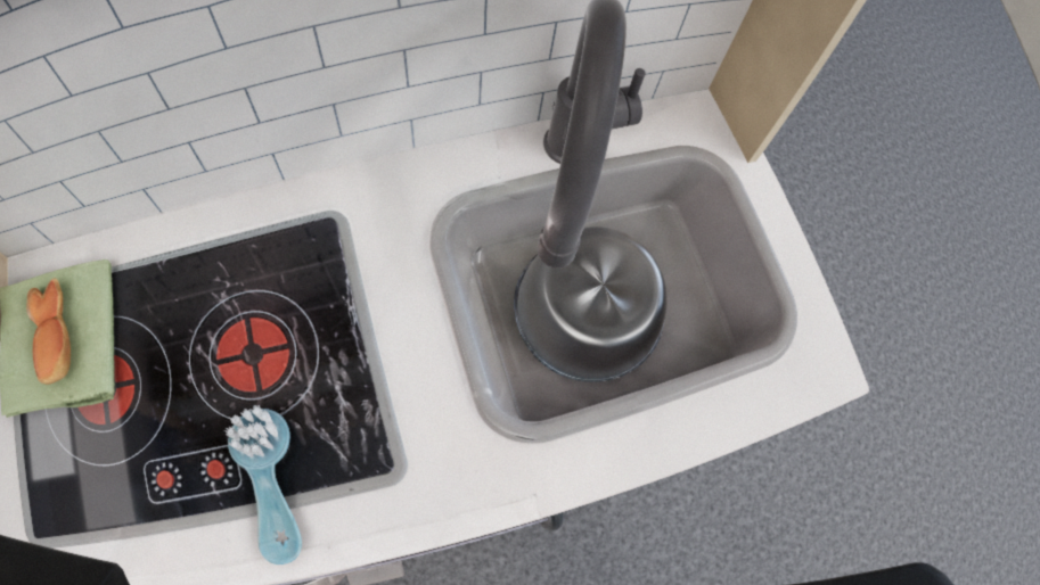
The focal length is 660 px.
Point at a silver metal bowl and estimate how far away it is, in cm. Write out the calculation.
Location: (615, 315)
Endpoints: (525, 344), (661, 270)
Apparent size = √((661 - 525)² + (344 - 270)²) = 155 px
Actual size ≈ 11.5 cm
Distance = focal length · actual size / apparent size = 660 · 11.5 / 155 = 49.0 cm
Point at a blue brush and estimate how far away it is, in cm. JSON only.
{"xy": [260, 445], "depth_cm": 37.7}
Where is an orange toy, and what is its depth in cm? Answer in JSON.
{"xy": [48, 339], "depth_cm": 38.5}
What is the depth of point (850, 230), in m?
1.20
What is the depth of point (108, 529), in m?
0.36
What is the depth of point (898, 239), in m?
1.19
